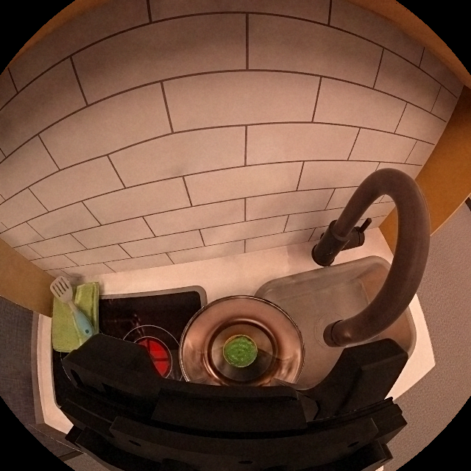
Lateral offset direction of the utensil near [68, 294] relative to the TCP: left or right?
left
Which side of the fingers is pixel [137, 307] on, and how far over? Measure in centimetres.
left 13.7 centimetres
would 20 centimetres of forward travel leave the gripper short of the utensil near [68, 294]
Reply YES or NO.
NO
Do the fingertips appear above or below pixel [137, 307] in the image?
below
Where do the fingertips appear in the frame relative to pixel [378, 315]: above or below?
below
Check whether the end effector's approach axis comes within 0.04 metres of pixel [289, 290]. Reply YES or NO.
NO
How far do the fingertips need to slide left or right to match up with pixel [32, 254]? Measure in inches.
left 12.0 inches
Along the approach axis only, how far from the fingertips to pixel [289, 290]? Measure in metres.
0.145 metres
